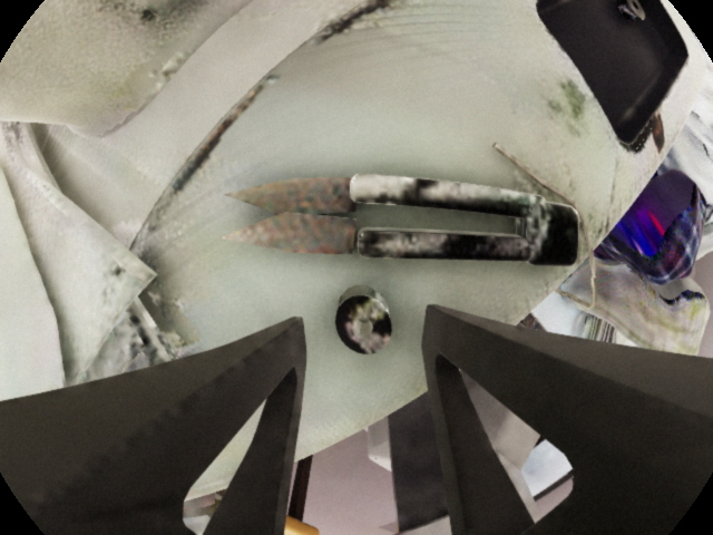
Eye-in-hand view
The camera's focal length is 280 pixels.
Point (523, 198) to the bobbin at pixel (355, 317), how far?
1) 6 centimetres 2) 11 centimetres 3) 3 centimetres
1) 6 centimetres
Judging from the image, how far is the thread snips at pixel (300, 233) from the string at pixel (507, 156)?
1) 3 centimetres 2) 6 centimetres 3) 13 centimetres
2) 6 centimetres
Please compute the straight-line distance between point (632, 106) and point (546, 215).
1) 2 centimetres 2) 10 centimetres 3) 6 centimetres 4) 3 centimetres
2) 10 centimetres
Please report the distance between the lens and the string at pixel (507, 156).
1) 2 centimetres 2) 7 centimetres 3) 4 centimetres 4) 1 centimetre
2) 7 centimetres
I'd like the distance from the camera to the bobbin at pixel (355, 317).
1) 2 centimetres 2) 1 centimetre 3) 8 centimetres 4) 4 centimetres
3) 8 centimetres
